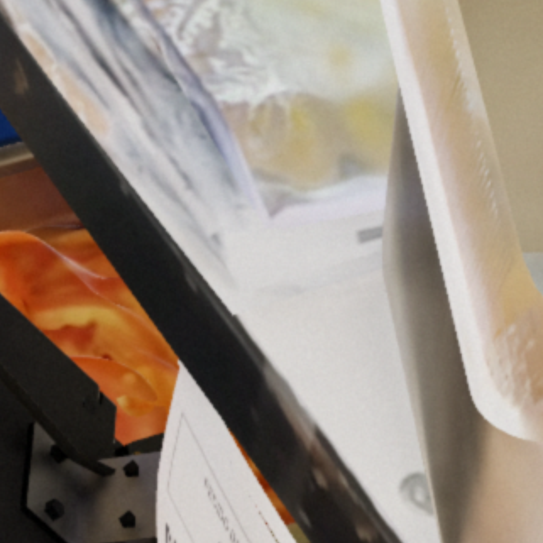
Report the depth value at the spot at pixel (175, 296). Give it in centimetres. Digits only. Answer: 73.5
how far the spot at pixel (156, 180) from the spot at pixel (80, 246)
Give it in centimetres. Digits only. Answer: 38.2
distance from camera to the spot at pixel (300, 454), in centimetres? Digits only. Answer: 70.2
Compute the depth of the spot at pixel (229, 325) in camera coordinates. Give it in centimetres. Digits only. Answer: 71.6
